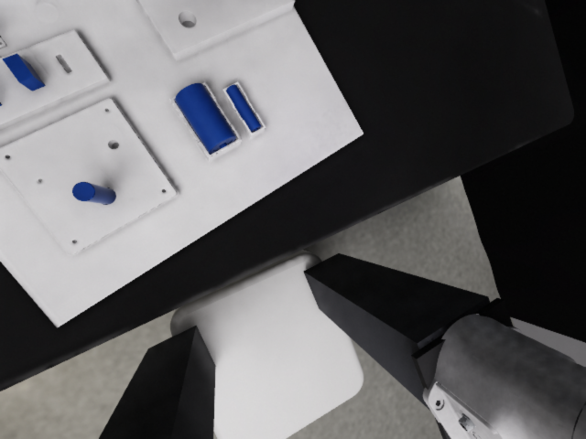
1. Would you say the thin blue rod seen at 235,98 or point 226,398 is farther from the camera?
Given the thin blue rod seen at 235,98 and point 226,398, the farther one from the lens is point 226,398.
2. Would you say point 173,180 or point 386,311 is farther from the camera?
Given point 173,180 and point 386,311, the farther one from the lens is point 386,311.
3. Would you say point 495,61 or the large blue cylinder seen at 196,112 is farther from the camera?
Given point 495,61 and the large blue cylinder seen at 196,112, the farther one from the lens is point 495,61.
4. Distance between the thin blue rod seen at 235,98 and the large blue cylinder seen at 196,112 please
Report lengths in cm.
As the crow flies, the thin blue rod seen at 235,98 to the large blue cylinder seen at 196,112 is 4.9 centimetres.
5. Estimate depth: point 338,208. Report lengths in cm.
Seen from the camera, point 338,208 lies at a depth of 32.9 centimetres.
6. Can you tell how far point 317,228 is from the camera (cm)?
The camera sees point 317,228 at a depth of 32.2 centimetres.
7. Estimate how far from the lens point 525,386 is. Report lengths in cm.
From where the picture was taken, point 525,386 is about 27.8 centimetres away.
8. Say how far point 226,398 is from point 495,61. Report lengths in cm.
A string stretched from point 226,398 to point 495,61 would measure 101.8 centimetres.
